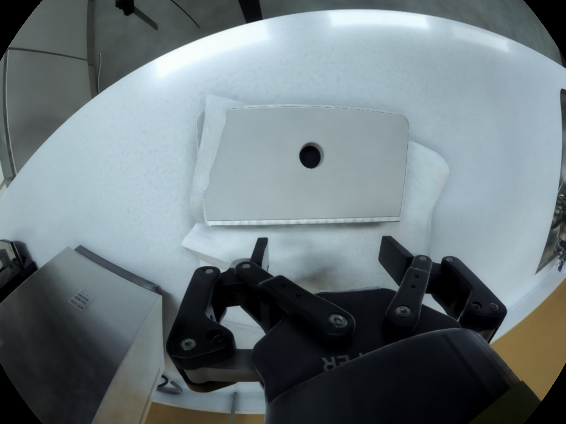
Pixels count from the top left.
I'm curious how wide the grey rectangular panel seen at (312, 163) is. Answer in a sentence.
I'd say 97 mm.
